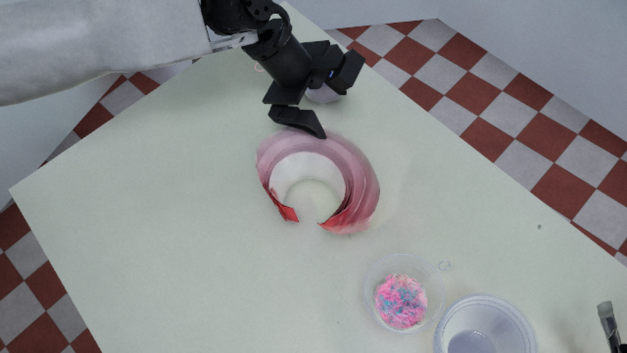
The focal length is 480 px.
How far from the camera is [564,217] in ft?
4.722

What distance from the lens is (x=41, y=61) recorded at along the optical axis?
0.496 m

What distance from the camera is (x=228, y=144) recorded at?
2.606ft

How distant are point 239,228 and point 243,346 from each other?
6.69 inches

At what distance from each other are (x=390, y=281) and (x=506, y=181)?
9.69 inches

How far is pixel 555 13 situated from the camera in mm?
1442

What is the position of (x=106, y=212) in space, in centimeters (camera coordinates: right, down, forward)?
(-32.8, 5.7, 75.7)

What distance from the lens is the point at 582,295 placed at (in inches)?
24.46

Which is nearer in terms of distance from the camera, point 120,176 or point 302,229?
point 302,229

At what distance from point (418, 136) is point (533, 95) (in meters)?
1.098

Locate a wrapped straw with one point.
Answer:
(607, 324)

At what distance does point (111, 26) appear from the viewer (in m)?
0.502

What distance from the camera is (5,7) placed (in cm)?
49.5

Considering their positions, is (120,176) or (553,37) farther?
(553,37)

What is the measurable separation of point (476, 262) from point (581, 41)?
1102 mm

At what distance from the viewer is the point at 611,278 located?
627mm

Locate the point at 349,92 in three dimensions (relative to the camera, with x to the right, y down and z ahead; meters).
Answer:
(0.061, -0.144, 0.820)
